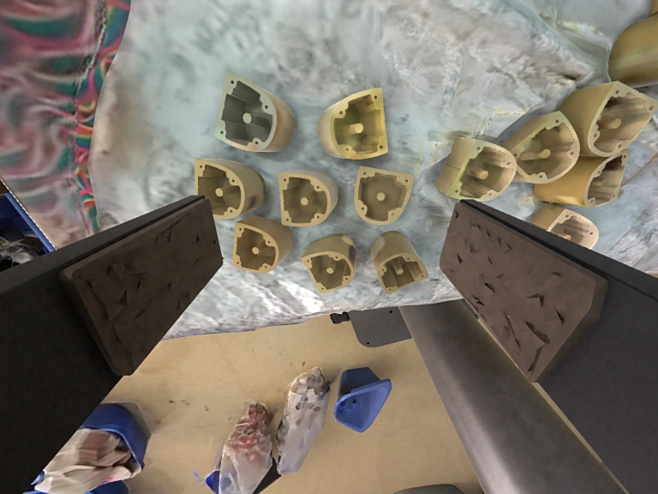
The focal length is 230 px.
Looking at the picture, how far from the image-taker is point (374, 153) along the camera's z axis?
0.622ft

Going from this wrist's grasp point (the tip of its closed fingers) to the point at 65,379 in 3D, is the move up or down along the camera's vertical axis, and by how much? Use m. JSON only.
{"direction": "down", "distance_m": 0.025}

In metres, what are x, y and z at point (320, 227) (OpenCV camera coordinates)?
(-0.010, -0.021, 0.253)

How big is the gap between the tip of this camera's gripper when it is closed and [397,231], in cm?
18.4

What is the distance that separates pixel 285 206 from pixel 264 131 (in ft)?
0.222

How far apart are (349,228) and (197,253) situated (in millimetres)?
193

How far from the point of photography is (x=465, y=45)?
6.96 inches

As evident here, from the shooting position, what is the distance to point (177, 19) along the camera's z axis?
166mm

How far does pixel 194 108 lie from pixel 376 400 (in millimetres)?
1487

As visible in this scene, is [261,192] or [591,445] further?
[261,192]

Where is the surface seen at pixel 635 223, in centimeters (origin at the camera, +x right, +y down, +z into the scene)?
(32.2, -2.5, 24.3)

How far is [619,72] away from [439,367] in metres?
0.468

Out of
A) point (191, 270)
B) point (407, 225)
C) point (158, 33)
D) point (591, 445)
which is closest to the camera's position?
point (591, 445)

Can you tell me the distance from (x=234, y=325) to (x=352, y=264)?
0.636 ft

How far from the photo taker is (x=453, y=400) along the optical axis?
40.9 centimetres

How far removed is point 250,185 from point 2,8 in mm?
215

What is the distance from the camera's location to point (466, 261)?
0.223ft

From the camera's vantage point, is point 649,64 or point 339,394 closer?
point 649,64

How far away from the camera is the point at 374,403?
1.279m

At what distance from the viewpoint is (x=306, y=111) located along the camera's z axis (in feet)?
0.669

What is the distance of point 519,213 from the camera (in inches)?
9.86

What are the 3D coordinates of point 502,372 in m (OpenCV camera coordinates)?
(0.296, 0.214, 0.394)

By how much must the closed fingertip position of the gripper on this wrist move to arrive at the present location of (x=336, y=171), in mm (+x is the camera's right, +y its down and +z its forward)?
(6, -70, 147)

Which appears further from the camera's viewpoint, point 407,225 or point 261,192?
point 407,225

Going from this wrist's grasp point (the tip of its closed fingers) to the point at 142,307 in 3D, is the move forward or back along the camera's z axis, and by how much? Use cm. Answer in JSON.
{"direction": "back", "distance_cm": 3.2}

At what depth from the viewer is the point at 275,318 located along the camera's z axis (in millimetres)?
311

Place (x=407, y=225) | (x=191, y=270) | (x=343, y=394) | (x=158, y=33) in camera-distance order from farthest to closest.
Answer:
(x=343, y=394) → (x=407, y=225) → (x=158, y=33) → (x=191, y=270)
